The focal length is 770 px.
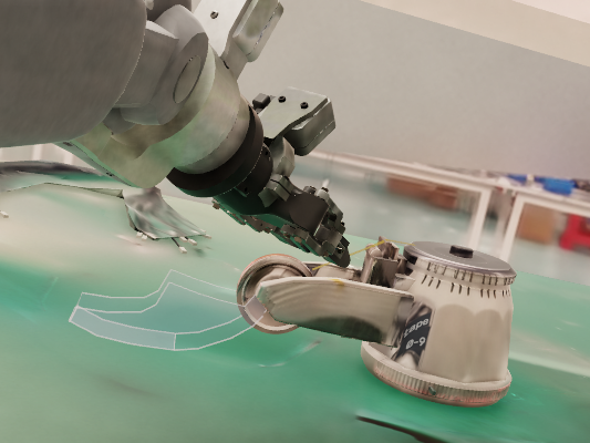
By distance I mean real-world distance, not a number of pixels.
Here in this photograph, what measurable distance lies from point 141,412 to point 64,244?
0.514 meters

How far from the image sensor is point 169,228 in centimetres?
127.7

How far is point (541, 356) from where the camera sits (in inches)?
39.51

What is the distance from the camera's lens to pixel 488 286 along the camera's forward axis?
77.4 cm

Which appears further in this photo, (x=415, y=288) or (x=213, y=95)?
(x=415, y=288)

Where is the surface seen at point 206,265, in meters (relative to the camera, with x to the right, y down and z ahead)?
(-0.130, 0.064, 1.122)

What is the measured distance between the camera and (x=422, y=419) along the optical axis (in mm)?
725

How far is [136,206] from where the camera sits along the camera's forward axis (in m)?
1.355

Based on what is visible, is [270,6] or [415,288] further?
[415,288]

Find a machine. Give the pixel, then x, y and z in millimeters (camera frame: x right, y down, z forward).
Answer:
[457,315], at (163, 93, 764)

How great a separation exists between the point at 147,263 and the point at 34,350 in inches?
14.66

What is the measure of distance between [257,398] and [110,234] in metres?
0.572

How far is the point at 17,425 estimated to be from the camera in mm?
567

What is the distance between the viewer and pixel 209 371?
0.737 meters

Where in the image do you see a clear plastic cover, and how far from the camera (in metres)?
(208, 307), 0.767 metres

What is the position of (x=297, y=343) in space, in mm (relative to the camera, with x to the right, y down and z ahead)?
(2, 138, 864)

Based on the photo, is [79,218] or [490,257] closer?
[490,257]

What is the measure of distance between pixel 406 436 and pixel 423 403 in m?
0.089

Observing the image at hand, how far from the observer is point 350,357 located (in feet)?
2.805
